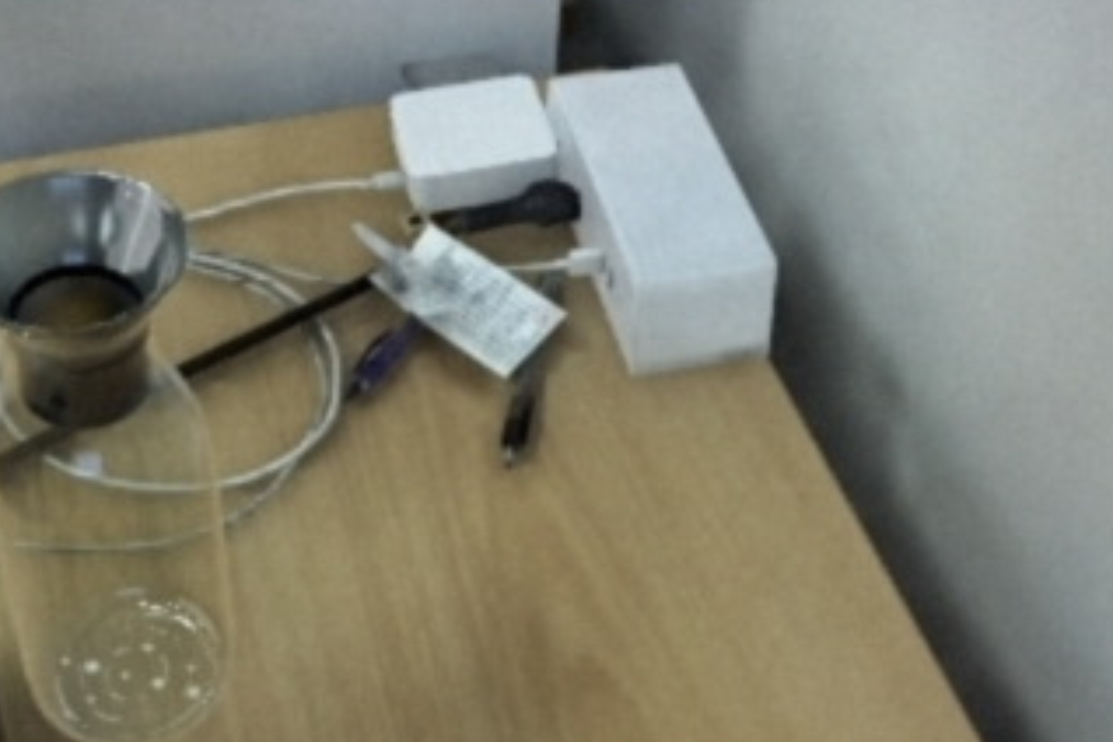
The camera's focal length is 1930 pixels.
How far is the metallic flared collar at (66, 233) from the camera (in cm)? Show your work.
Real size: about 6.4 cm
Endpoints: (66, 168), (66, 336)
Size in the image = 336 - 168 = 168 px
Distance = focal length * real size / size in the image = 1930 * 6.4 / 168 = 73.5 cm
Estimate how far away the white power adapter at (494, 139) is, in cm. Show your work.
Real size: about 8.5 cm
Endpoints: (399, 155), (552, 130)
Size in the image = sqrt((552 - 399)^2 + (155 - 130)^2) = 155 px
Distance = focal length * real size / size in the image = 1930 * 8.5 / 155 = 105.8 cm
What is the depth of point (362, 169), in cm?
108.5
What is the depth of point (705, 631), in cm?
87.9
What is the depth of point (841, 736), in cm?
84.4
